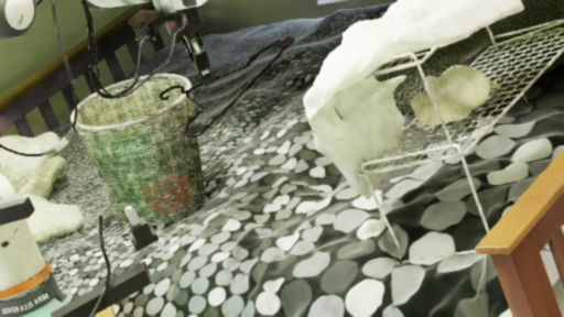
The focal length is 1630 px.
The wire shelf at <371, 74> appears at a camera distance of 9 ft.
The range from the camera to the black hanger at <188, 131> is 10 ft.
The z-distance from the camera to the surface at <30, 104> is 15 ft.
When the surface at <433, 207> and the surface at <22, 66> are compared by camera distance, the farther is the surface at <22, 66>.
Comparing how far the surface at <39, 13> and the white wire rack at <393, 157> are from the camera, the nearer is the white wire rack at <393, 157>.
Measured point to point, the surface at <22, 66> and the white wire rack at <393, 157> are 7 ft apart.
